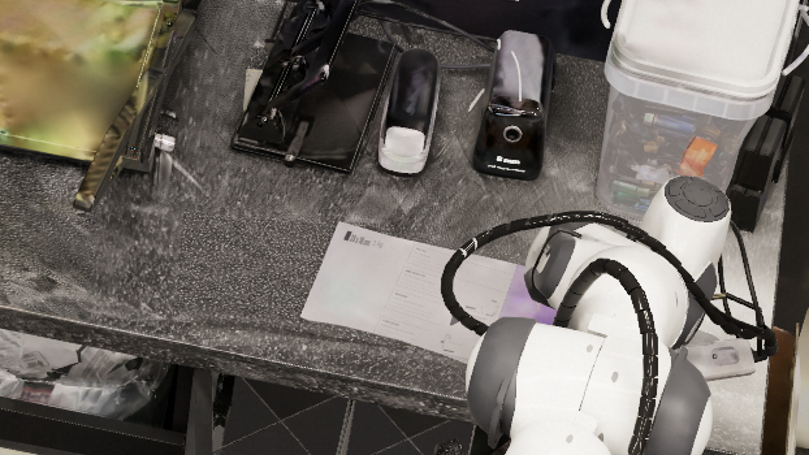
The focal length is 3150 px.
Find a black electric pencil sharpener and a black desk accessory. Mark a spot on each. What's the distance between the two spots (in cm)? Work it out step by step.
Black electric pencil sharpener: at (524, 105), depth ≈ 366.6 cm
Black desk accessory: at (331, 79), depth ≈ 380.4 cm
Difference across the image ≈ 22.7 cm
Depth difference = 380.4 − 366.6 = 13.8 cm
Distance = √(difference across the image² + depth difference²) = √(22.7² + 13.8²) = 26.6 cm
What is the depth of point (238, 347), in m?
3.473
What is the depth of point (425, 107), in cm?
370.1
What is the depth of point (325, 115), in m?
3.758
